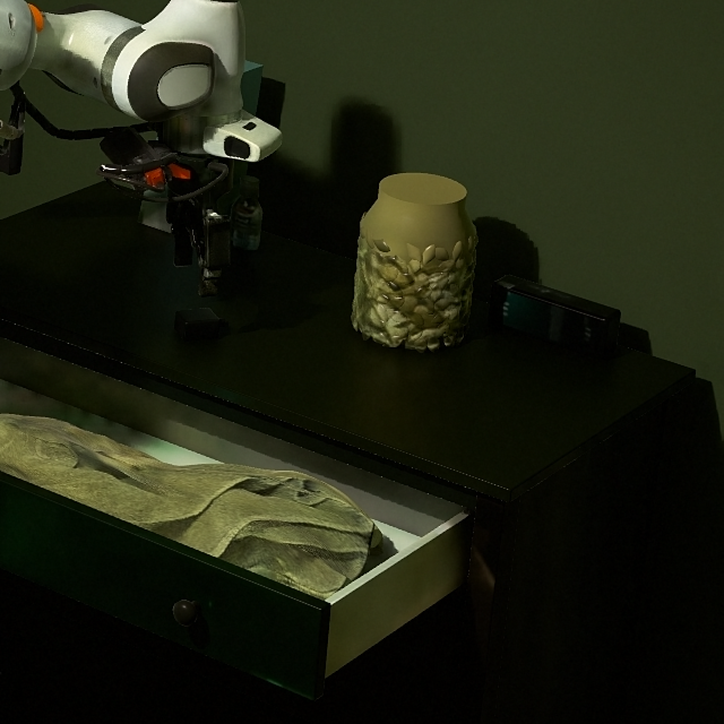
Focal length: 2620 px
1. Give the depth of the black charger near column 204, row 317 relative to the camera. (Unit: m) Roughly is fine.
About 3.0 m.
2. Give the depth of the spot at column 19, row 269 relative to the camera. (Unit: m) Roughly is fine.
About 3.1 m.
3. Along the viewing direction, how far away is the small bottle near column 249, row 194, in m? Roughly is fine.
About 3.2 m.
4. How distant is the small bottle near column 249, row 194 from the black rectangular box near column 508, row 309, in m? Roughly is fine.
About 0.4 m.
5. closer one? the spot at column 658, row 566 / the spot at column 65, row 537
The spot at column 65, row 537.
6. From this vantage point, how far off is the black rectangular box near column 508, row 309, in m? Roughly is fine.
About 3.1 m.
